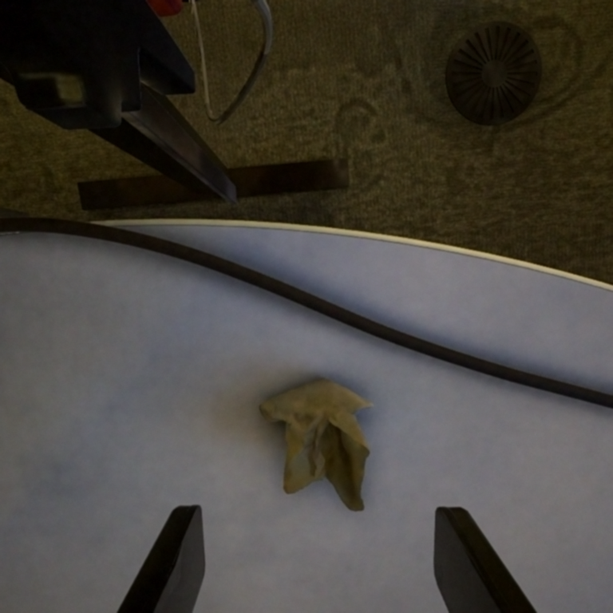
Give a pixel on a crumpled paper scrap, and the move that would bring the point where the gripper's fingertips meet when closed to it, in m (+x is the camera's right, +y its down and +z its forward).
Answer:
(322,438), offset (0.003, -0.006, 0.046)

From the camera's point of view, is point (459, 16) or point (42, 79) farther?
point (459, 16)

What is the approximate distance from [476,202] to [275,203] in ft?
1.617

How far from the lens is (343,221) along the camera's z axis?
85.3 cm

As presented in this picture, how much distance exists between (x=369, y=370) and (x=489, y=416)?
0.199 ft

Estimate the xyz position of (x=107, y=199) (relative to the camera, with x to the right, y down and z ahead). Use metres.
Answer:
(-0.450, -0.241, 0.780)

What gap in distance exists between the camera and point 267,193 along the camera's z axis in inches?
30.72

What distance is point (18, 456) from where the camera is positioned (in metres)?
0.164

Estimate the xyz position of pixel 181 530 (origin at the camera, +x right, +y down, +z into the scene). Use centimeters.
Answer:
(-2.9, 5.3, 8.2)

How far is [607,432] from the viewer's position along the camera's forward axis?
0.534ft

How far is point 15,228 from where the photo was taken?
0.462 feet

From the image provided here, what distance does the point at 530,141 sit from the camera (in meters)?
0.827

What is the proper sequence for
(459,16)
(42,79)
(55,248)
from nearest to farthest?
(42,79)
(55,248)
(459,16)

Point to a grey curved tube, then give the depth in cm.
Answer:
[267, 33], 16.7 cm

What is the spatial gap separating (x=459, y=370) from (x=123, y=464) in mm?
164

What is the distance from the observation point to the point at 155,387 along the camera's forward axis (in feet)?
0.523

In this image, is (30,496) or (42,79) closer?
(42,79)

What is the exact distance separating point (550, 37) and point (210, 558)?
114.4 cm

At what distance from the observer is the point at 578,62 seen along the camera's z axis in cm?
80.2

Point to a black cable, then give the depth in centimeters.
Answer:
(145, 244), 13.9 centimeters
